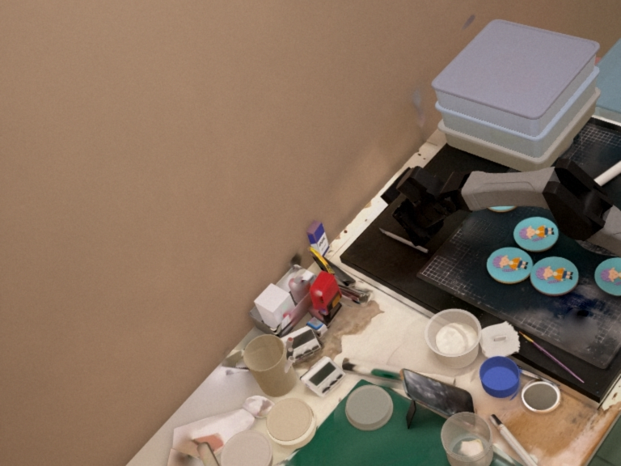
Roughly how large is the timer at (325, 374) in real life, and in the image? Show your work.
Real size ≈ 7.4 cm
Opposite edges: (311, 389), (335, 364)
Size in the image = √((335 − 311)² + (389 − 364)²) = 35 px
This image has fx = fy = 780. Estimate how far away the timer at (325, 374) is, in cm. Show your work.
Depth = focal length × real size / size in the image = 780 × 7.4 / 35 = 164.9 cm
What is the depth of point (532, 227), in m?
1.765
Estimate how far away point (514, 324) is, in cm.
162.0
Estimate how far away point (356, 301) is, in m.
1.778
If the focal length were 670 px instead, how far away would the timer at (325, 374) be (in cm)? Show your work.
Depth = focal length × real size / size in the image = 670 × 7.4 / 35 = 141.7 cm
